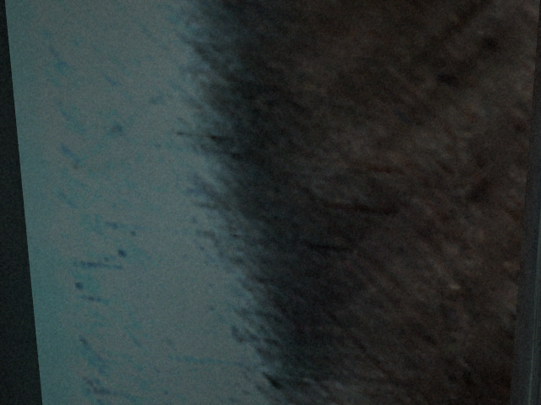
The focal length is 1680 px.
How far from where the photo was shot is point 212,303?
502 millimetres

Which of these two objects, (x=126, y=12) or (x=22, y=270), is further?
(x=22, y=270)

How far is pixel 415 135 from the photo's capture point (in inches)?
18.03

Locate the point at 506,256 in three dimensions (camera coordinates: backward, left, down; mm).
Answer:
(-469, -66, 15)

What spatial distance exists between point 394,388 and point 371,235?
5.3 centimetres

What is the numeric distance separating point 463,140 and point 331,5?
0.052 meters

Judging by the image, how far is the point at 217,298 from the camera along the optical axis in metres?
0.501

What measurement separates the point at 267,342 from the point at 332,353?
0.066 feet

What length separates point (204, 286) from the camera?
500mm

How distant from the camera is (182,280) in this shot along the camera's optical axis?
19.72 inches

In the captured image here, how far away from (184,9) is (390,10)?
57 millimetres

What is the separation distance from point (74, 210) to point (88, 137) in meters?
0.026

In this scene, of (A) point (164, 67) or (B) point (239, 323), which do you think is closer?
(A) point (164, 67)

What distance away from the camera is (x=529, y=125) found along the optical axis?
448 millimetres

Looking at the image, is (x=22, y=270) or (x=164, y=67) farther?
(x=22, y=270)

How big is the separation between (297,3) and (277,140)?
4.2 centimetres

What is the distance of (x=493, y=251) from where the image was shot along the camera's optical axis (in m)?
0.470

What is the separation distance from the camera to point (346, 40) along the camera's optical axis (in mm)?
449

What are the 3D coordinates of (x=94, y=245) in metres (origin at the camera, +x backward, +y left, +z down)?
(-0.502, 0.053, 0.013)

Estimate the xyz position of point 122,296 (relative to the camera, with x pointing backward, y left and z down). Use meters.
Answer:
(-0.509, 0.045, 0.029)

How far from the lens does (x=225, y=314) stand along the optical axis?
50.3 cm
